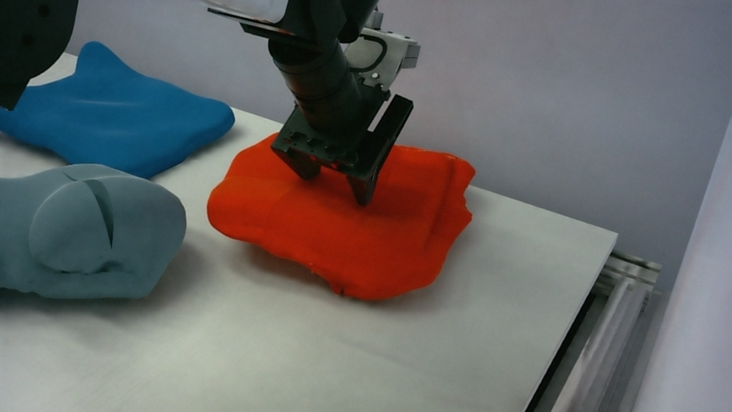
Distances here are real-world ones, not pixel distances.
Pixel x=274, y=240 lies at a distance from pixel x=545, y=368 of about 26.2 cm.
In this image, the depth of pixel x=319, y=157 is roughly 62.1 cm.
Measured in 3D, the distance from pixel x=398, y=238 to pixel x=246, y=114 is 46.3 cm.
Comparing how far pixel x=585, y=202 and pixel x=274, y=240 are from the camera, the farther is pixel x=585, y=202.
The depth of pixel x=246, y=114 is 98.3 cm.
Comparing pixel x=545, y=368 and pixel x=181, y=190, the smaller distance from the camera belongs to pixel x=545, y=368.
